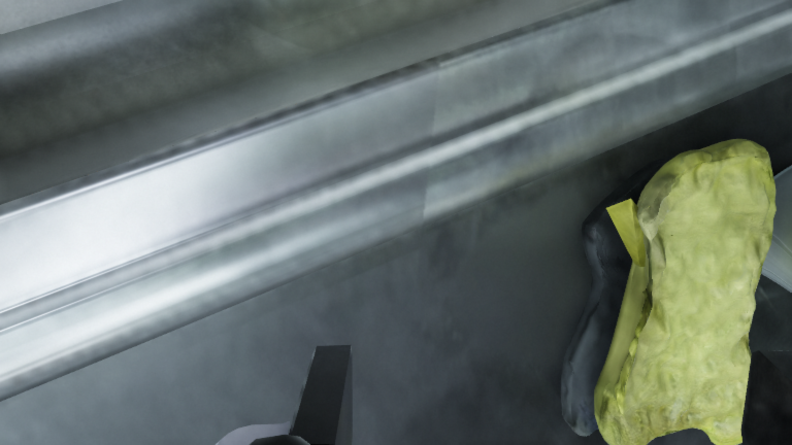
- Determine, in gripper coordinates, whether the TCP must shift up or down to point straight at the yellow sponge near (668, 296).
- down
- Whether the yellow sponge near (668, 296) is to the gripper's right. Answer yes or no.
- yes
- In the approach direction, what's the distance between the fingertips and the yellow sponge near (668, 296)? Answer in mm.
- 80 mm
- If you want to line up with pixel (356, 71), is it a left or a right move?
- left
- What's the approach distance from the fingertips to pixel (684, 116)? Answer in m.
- 0.104 m
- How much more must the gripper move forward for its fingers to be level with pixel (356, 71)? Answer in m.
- 0.084 m
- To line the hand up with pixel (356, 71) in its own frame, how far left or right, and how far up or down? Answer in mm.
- left by 42 mm, up by 55 mm
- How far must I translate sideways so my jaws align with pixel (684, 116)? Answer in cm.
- right by 6.4 cm
